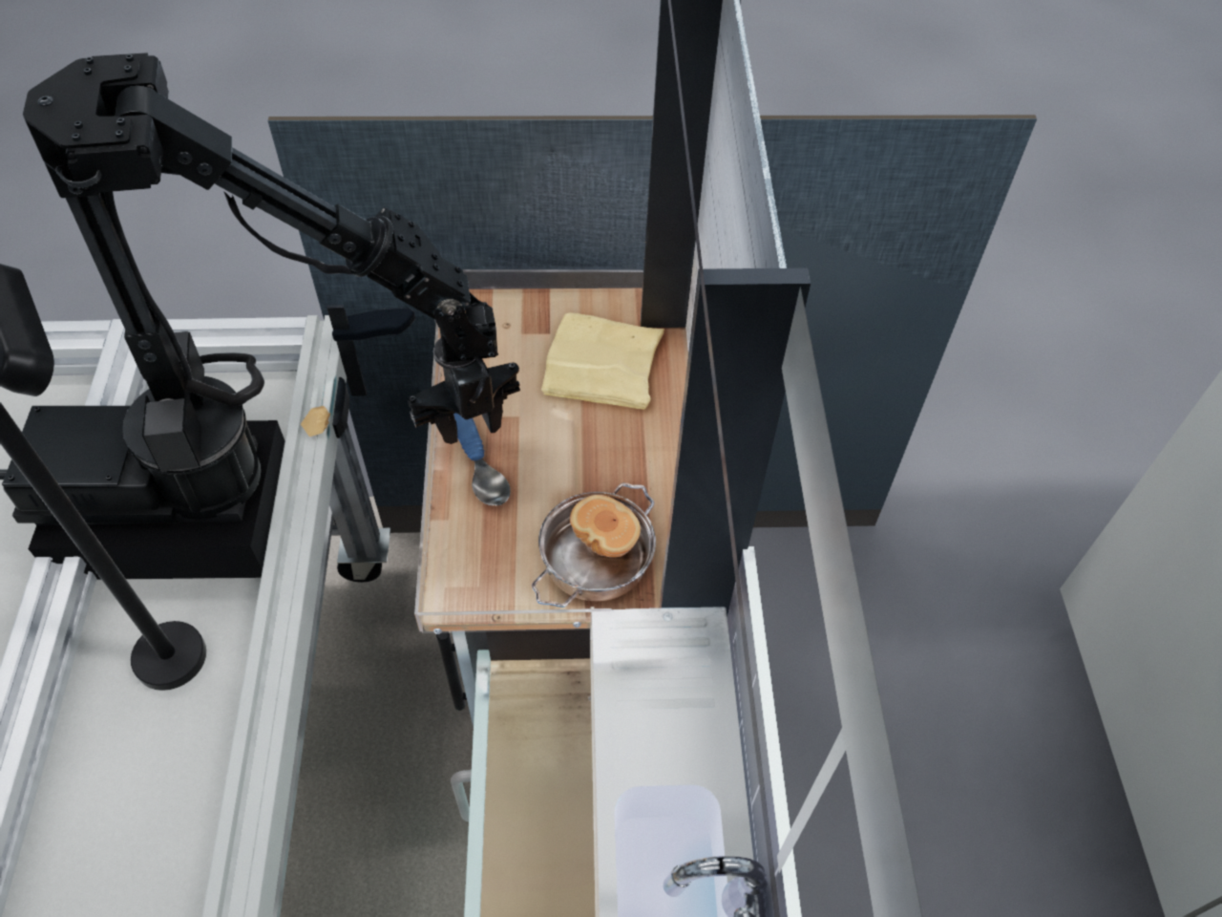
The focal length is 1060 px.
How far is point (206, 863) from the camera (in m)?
0.81
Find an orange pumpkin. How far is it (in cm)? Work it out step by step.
Location: (619, 527)
Edge pixels: (585, 544), (624, 505)
Size in pixels = sqrt((624 - 585)**2 + (544 - 505)**2) = 55 px
Actual size ~ 4.7 cm
Distance from the camera = focal length * actual size / size in pixels = 1060 * 4.7 / 55 = 90.6 cm
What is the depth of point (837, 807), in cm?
131.1
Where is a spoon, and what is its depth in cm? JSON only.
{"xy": [487, 489], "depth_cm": 95.6}
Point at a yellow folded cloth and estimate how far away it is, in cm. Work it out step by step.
Location: (598, 375)
Edge pixels: (548, 351), (649, 370)
Size in pixels = sqrt((649 - 548)**2 + (370 - 351)**2) = 103 px
Actual size ~ 10.2 cm
Distance from the camera = focal length * actual size / size in pixels = 1060 * 10.2 / 103 = 105.0 cm
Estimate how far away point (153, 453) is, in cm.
82.7
